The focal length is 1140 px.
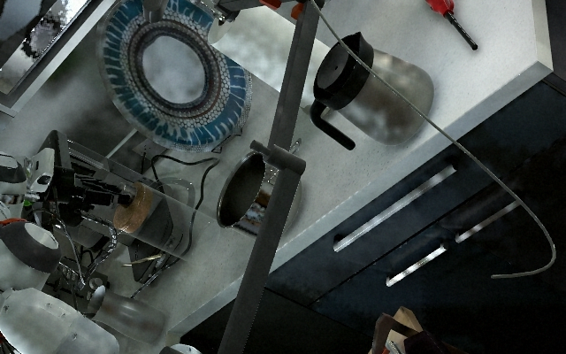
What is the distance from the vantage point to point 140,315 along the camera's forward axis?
2543mm

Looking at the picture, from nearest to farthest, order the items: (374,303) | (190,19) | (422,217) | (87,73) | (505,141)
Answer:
1. (505,141)
2. (422,217)
3. (374,303)
4. (190,19)
5. (87,73)

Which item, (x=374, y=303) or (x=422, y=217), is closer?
(x=422, y=217)

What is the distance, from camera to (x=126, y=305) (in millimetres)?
2536

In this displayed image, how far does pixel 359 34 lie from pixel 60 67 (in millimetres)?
1101

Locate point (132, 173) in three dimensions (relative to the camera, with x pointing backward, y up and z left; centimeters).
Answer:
(-283.1, 1.0, 37.3)

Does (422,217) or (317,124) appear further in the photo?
(422,217)

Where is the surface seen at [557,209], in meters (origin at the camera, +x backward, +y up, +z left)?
(-2.145, -0.061, -0.515)

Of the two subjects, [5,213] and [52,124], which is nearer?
[5,213]

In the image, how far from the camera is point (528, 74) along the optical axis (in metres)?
1.85

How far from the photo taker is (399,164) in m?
2.05

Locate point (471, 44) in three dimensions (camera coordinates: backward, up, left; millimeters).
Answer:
(-1984, 229, -327)

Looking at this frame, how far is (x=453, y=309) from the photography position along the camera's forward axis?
243.3 centimetres

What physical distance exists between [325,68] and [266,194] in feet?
1.03

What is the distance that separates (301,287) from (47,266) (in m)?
0.67

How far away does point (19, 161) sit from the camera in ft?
7.79

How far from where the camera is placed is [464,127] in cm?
196.2

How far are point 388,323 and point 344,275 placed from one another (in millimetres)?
340

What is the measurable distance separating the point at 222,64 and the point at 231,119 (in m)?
0.14

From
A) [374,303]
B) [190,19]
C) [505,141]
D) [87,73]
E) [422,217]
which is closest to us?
[505,141]

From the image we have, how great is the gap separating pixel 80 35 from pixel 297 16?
0.76 metres

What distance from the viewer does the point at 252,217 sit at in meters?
2.24

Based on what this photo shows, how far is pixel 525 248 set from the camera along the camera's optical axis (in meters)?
2.25
